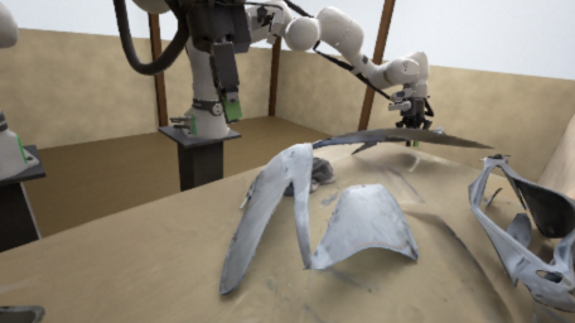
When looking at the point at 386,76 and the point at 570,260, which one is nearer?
the point at 570,260

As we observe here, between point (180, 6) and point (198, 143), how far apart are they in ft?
1.940

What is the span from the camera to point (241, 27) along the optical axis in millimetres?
405

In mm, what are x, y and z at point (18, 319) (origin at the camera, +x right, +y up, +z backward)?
(-303, -178, -290)

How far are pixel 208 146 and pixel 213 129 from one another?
3.47 inches

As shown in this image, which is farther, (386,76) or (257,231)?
(386,76)

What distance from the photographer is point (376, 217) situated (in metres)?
0.480

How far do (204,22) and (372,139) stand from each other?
2.271 feet

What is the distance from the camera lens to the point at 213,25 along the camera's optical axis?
1.254ft

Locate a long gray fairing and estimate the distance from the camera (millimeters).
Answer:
[373, 139], 925 millimeters

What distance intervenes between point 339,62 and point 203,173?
0.706m

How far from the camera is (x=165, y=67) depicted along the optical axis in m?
0.452

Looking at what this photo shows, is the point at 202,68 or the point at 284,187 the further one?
the point at 202,68

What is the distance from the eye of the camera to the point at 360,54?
3.368ft

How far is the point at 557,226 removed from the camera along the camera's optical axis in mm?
574

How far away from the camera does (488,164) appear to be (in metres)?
0.658

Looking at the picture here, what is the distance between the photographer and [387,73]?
3.255 feet

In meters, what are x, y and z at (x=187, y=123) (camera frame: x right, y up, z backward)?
(-0.401, 0.153, -1.039)
